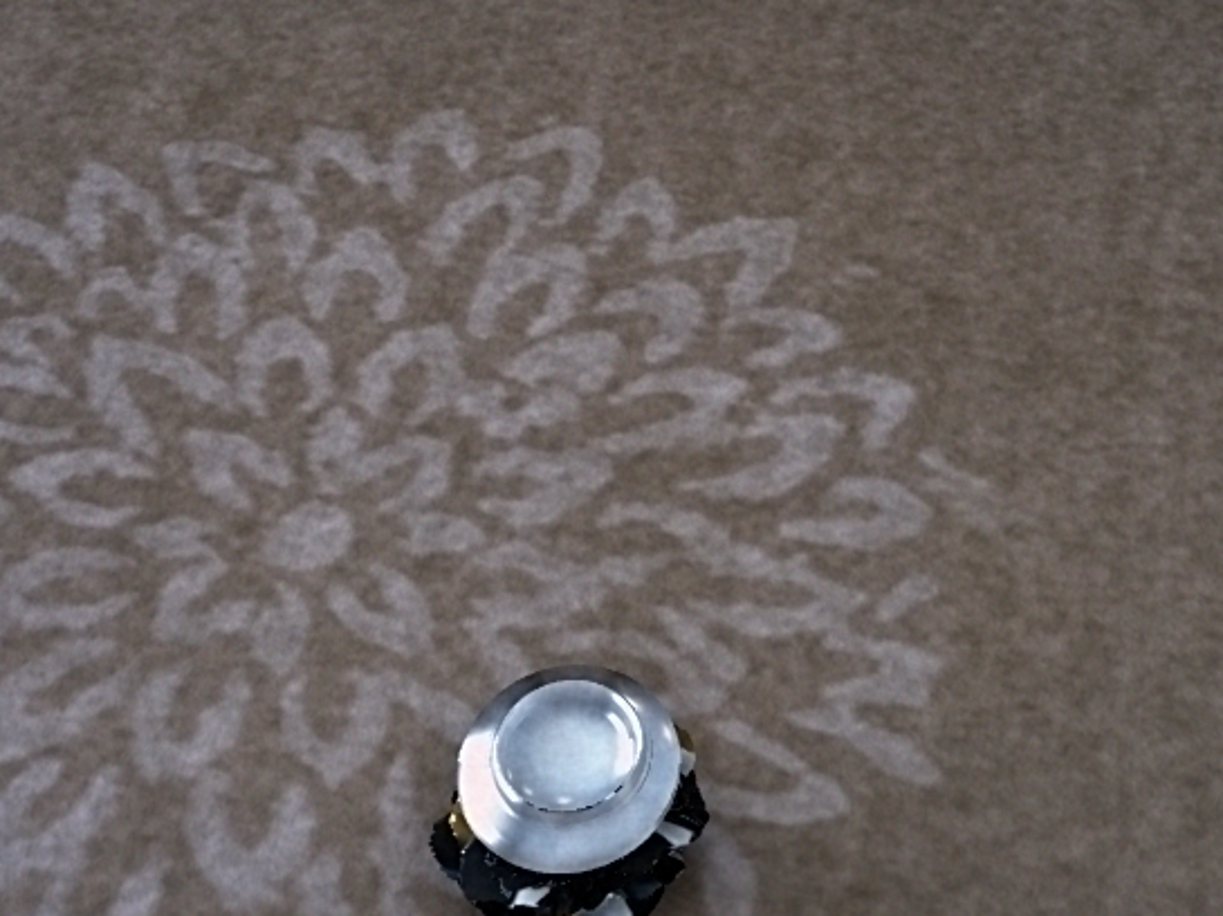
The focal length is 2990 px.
the small crumpled container at pixel (x=611, y=798) camera range: 81.4 centimetres
the small crumpled container at pixel (x=611, y=798) grip opening: 7.6 centimetres
